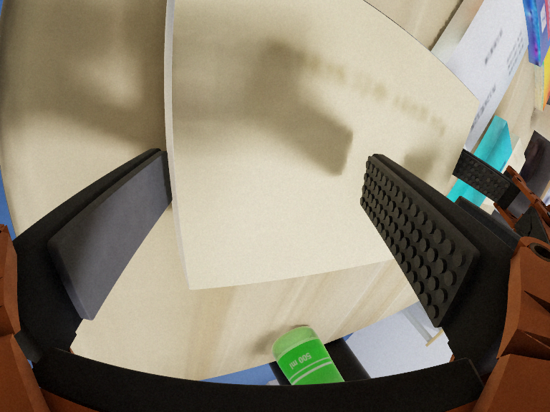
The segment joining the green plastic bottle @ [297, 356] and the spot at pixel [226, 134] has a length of 295 millimeters.
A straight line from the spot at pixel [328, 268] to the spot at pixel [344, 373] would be 351 millimeters long.
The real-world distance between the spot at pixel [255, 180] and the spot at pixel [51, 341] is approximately 79 millimeters.
